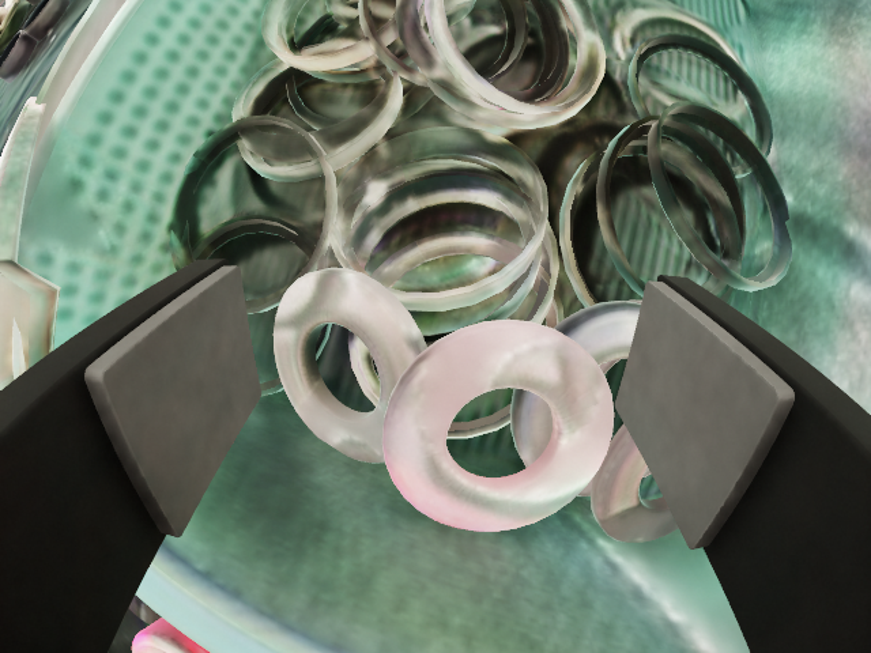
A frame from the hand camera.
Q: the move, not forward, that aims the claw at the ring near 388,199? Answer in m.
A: 0.018m left / 0.015m up
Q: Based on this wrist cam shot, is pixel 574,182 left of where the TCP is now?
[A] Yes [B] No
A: [B]
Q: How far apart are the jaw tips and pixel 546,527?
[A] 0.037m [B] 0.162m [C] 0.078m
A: [C]
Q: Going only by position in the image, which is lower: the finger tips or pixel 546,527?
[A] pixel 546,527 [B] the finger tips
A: [A]
